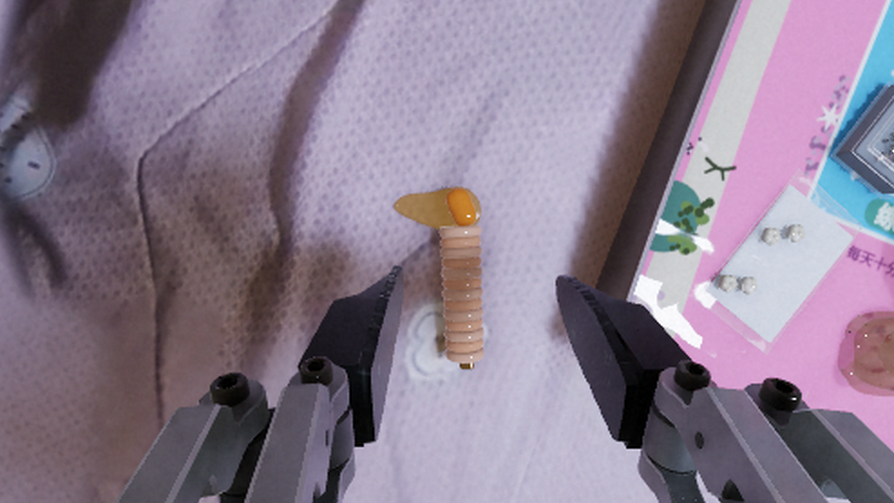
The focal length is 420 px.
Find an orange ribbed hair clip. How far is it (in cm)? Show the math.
Location: (451, 221)
Endpoints: (432, 192), (483, 336)
Size in pixels = √((483 − 432)² + (336 − 192)²) = 153 px
Real size ≈ 6.6 cm
Depth = focal length × real size ÷ size in pixels = 420 × 6.6 ÷ 153 = 18.1 cm
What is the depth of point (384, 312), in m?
0.097
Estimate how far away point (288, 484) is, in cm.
4.5
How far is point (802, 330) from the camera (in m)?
0.199
